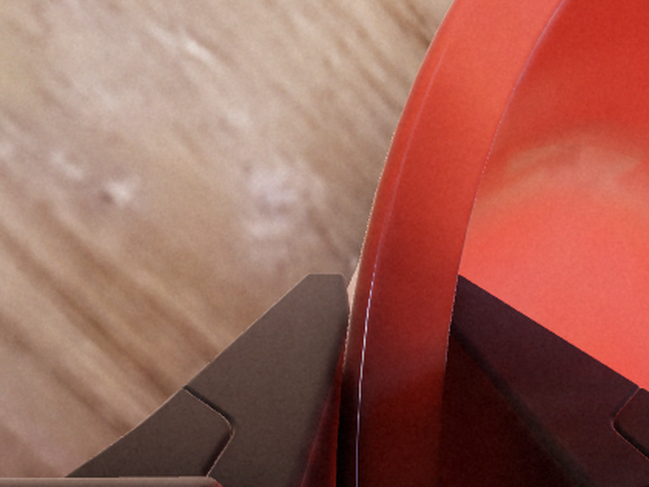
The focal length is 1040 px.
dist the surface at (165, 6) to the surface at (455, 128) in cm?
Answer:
7.4
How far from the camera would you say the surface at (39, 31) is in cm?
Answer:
14.0
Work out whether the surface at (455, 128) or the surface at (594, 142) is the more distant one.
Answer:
surface at (594, 142)
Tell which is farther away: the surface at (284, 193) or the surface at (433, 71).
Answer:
surface at (284, 193)
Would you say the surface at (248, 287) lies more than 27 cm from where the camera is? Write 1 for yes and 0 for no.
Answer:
0
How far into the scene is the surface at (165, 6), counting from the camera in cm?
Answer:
14.9
